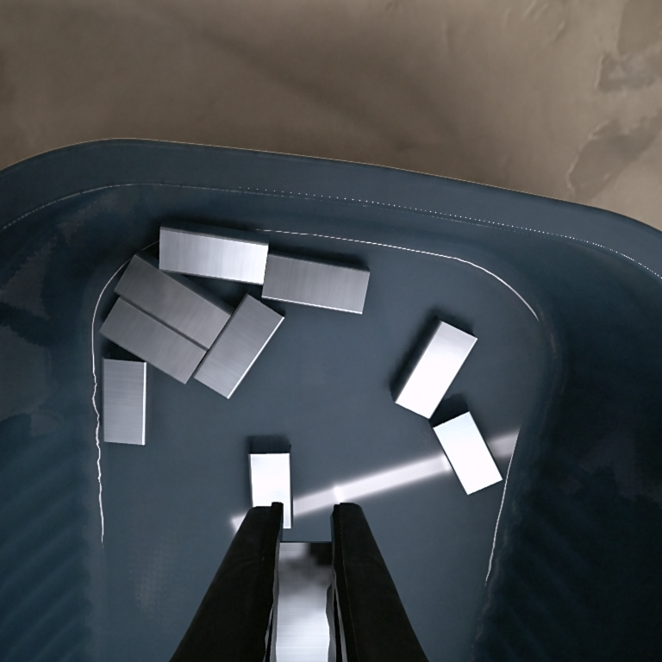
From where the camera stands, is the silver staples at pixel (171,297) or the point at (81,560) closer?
silver staples at pixel (171,297)

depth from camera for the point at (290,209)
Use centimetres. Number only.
13.8

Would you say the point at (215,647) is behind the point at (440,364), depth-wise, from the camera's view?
no

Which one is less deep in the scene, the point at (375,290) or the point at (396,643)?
point at (396,643)

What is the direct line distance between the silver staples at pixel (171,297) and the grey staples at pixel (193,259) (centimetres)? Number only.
1.3

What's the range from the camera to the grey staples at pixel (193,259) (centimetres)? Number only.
14.0

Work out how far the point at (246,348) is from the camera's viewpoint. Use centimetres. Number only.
15.0

